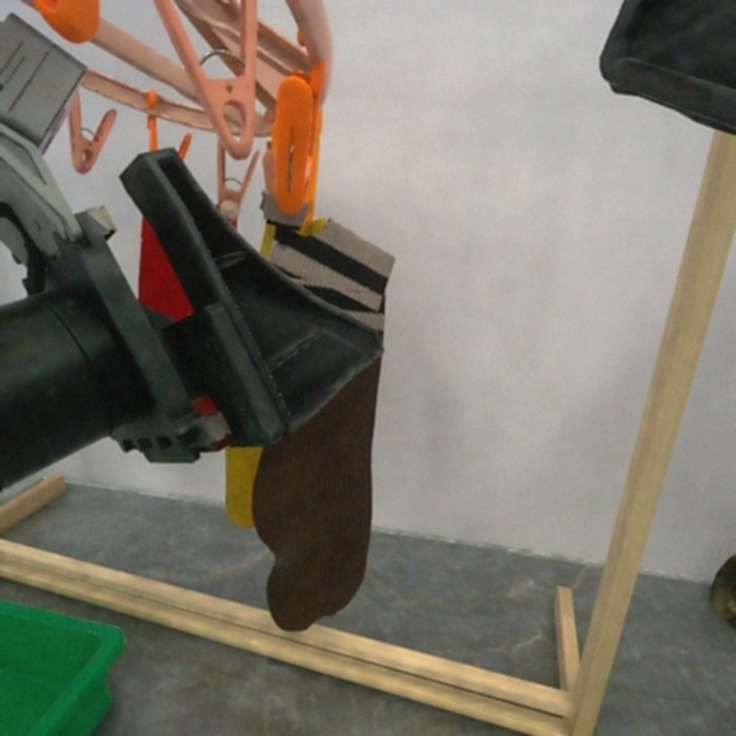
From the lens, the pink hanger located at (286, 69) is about 9.7 inches away.
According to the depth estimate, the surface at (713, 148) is 9.0 inches from the camera.
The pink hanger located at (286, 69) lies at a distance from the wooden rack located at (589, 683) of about 15.9 inches.
